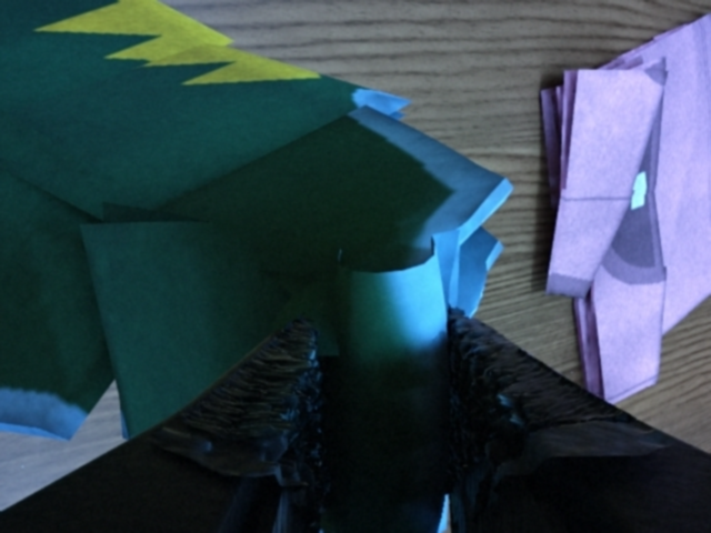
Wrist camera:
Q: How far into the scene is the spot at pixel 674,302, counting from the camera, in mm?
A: 648
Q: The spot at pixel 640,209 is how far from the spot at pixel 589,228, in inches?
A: 2.0
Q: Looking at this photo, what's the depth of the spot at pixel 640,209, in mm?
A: 538
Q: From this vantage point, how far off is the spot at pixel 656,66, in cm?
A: 50.7
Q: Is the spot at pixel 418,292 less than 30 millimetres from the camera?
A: No.
